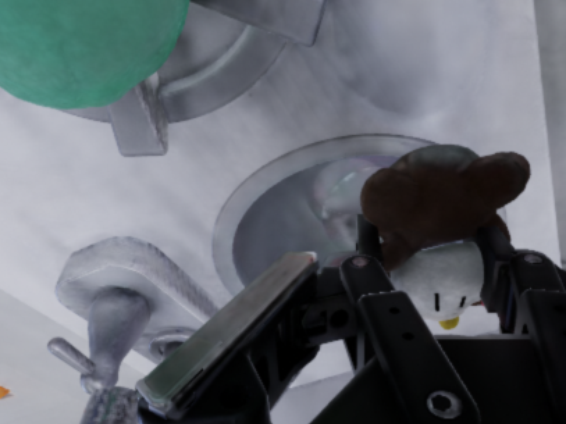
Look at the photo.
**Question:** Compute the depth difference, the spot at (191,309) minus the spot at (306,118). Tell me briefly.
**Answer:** Approximately 6.5 cm.

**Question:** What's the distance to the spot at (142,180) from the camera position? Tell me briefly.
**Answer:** About 21.7 cm.

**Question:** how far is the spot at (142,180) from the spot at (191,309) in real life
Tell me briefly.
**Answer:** Straight line: 8.2 cm.

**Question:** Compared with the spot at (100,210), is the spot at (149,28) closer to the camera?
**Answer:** yes

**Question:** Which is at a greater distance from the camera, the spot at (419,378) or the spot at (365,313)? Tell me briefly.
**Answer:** The spot at (365,313) is farther.

